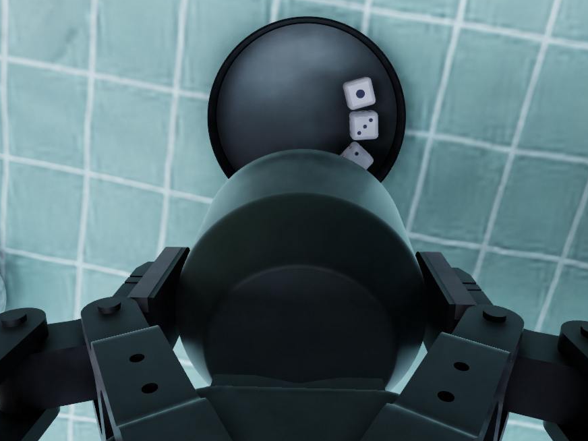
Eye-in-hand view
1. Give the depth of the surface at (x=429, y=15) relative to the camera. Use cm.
20.0 cm.
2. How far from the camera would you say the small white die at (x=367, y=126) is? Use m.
0.200 m.
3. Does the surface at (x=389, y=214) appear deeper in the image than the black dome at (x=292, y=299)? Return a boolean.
True
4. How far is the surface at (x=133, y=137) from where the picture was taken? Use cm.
21.9 cm.
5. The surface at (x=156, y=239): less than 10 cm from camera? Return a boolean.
False
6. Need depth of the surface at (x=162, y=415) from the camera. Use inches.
2.6 in.
